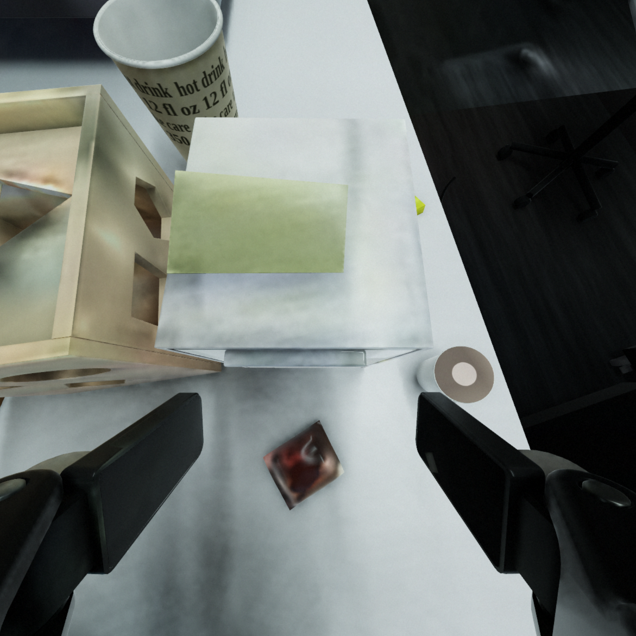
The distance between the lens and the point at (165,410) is 0.064 meters.
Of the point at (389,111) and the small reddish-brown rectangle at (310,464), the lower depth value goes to the small reddish-brown rectangle at (310,464).
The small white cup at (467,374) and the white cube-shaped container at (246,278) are 0.174 meters apart.
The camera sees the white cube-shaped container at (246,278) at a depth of 0.100 meters.
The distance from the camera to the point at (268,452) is 0.197 meters.
